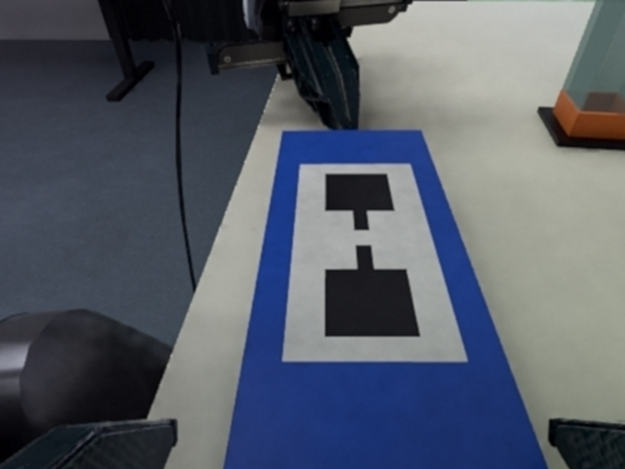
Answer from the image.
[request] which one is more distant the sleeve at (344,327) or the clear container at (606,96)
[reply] clear container
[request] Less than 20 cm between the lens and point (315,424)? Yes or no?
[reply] Yes
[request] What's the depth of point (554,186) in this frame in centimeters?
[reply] 20.3
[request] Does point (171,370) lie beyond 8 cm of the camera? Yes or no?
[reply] Yes
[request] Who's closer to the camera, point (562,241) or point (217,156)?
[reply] point (562,241)
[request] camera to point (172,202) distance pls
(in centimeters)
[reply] 161.5
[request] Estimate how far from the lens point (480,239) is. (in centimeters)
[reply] 17.3
